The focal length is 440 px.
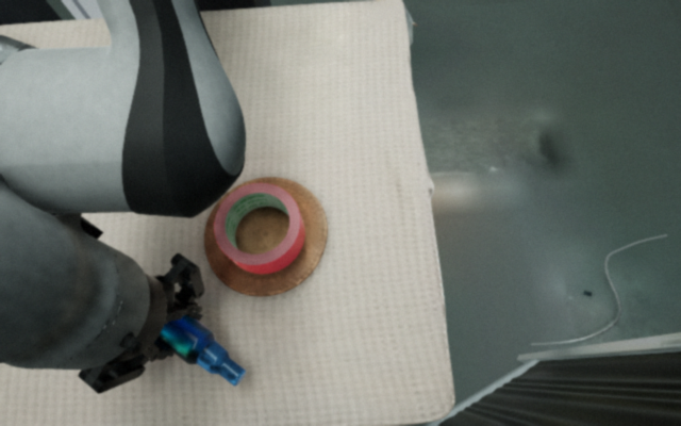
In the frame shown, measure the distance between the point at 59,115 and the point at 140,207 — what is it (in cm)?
5.9

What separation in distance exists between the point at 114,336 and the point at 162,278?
114mm

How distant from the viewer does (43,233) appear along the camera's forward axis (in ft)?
0.72

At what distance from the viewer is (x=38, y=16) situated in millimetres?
951

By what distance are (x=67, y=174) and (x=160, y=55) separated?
0.08 metres

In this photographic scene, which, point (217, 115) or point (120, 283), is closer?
point (217, 115)

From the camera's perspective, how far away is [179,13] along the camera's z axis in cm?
21.7

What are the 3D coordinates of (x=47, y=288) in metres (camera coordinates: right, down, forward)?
(-0.146, 0.037, 0.217)

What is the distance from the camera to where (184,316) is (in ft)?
1.52

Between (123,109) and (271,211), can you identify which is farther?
(271,211)

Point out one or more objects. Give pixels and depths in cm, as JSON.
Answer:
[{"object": "red tape", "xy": [223, 219], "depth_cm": 50.9}]

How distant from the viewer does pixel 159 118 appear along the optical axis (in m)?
0.21

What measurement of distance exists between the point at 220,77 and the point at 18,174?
0.376ft

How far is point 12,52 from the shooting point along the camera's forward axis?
23.5 cm

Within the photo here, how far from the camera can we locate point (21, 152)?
21.7cm

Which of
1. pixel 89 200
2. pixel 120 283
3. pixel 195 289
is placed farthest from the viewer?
pixel 195 289

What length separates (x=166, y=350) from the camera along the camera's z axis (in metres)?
0.45

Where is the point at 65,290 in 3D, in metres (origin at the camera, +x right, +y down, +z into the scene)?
(-0.145, 0.041, 0.229)
